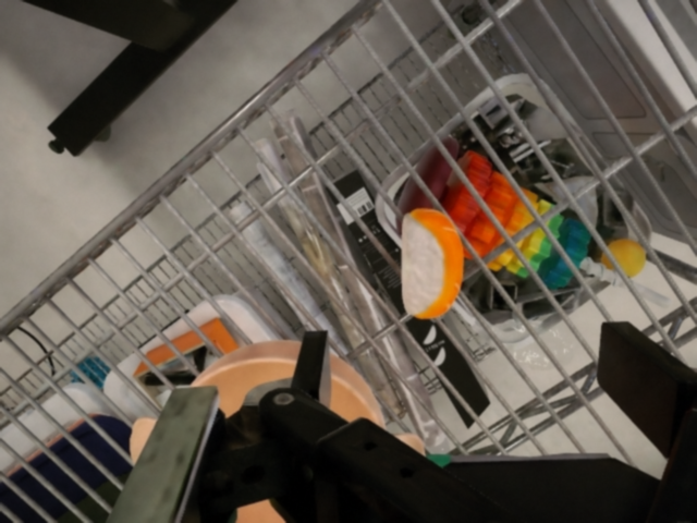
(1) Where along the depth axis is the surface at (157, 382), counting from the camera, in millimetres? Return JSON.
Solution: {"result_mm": 702}
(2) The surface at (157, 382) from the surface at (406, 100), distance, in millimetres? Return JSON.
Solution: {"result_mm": 601}
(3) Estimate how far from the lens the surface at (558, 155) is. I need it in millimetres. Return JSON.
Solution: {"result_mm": 743}
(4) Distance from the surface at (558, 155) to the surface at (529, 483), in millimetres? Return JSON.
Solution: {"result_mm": 747}
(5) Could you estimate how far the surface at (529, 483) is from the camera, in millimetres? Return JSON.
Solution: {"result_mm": 86}
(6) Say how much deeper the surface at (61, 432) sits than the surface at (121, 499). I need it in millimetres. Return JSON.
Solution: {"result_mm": 242}
